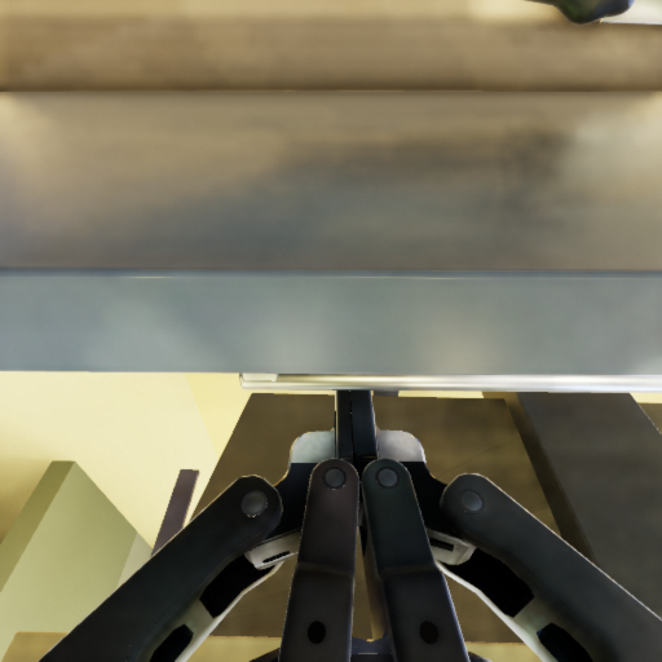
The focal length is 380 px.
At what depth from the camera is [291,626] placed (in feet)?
0.211

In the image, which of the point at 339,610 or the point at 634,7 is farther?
the point at 634,7

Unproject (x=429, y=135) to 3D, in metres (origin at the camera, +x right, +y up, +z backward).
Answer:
(0.029, 0.057, -0.109)

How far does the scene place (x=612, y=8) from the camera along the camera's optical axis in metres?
0.129

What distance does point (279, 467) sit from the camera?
244 millimetres

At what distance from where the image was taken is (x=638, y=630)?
66 millimetres

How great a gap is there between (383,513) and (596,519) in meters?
0.189

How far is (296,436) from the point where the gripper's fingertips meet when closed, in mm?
145

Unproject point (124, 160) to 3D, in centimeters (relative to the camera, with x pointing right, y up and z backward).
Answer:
(-5.1, 4.2, -9.2)

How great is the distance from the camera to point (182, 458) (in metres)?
1.740

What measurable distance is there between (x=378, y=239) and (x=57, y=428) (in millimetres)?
1970

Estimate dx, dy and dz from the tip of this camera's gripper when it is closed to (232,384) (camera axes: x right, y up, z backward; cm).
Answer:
(-37.2, -18.2, -125.4)

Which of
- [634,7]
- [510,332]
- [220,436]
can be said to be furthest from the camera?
[220,436]

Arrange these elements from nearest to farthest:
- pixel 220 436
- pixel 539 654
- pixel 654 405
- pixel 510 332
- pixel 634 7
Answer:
pixel 510 332 → pixel 539 654 → pixel 634 7 → pixel 654 405 → pixel 220 436

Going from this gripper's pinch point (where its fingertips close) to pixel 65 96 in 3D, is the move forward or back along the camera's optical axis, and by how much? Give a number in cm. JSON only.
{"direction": "forward", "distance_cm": 2.1}

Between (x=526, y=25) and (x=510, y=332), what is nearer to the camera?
(x=510, y=332)

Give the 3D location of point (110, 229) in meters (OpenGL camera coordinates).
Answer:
(-0.038, 0.018, -0.065)

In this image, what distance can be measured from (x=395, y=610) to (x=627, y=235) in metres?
0.076

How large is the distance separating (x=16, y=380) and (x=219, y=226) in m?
1.758

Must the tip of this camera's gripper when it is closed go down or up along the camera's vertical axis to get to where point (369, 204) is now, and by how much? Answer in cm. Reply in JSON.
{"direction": "up", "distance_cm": 4.1}

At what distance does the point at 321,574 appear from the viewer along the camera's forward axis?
2.79 inches

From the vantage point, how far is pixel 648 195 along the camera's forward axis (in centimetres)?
7.5

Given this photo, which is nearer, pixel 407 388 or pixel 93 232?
pixel 93 232

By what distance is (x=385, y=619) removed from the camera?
0.069 metres

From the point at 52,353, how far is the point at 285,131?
0.282ft

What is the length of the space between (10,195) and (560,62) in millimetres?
191

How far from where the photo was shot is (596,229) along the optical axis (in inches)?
2.54
